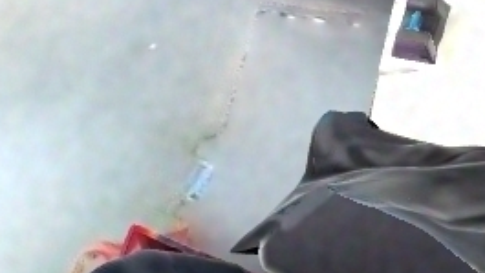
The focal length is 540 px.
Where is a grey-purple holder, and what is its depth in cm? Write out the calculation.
Pixel: (432, 19)
Opposite edges: (400, 21), (442, 33)
Size in the image = sqrt((442 - 400)**2 + (33 - 21)**2) = 44 px
Physical size ~ 7.5 cm
Distance from the camera = focal length * physical size / size in the image = 540 * 7.5 / 44 = 92.0 cm
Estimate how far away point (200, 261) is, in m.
1.367
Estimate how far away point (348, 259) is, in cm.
72.8
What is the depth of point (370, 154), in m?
0.903
